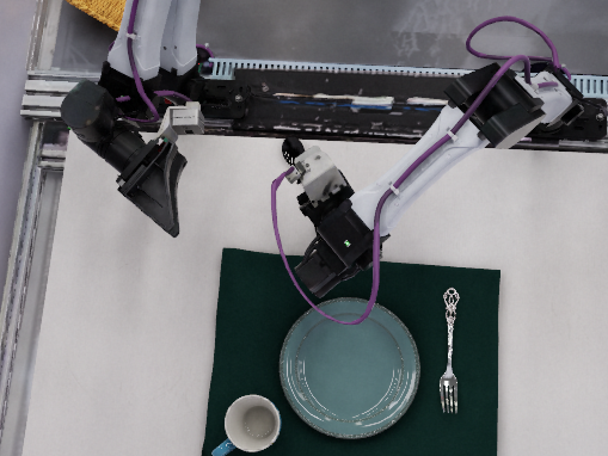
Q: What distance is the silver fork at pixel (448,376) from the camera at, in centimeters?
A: Maybe 118.8 cm.
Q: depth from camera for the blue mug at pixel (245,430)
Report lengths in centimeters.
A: Its depth is about 117.4 cm.
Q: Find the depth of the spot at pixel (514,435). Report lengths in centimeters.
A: 116.8 cm.
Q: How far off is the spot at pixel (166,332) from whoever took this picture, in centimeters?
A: The camera is 123.4 cm from the spot at pixel (166,332).
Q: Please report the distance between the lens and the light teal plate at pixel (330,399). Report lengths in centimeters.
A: That's 118.1 cm.
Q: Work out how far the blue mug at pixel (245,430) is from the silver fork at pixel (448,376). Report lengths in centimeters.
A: I get 33.4 cm.
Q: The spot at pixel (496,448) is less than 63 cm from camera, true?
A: no
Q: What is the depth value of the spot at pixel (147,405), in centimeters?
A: Roughly 120.5 cm.
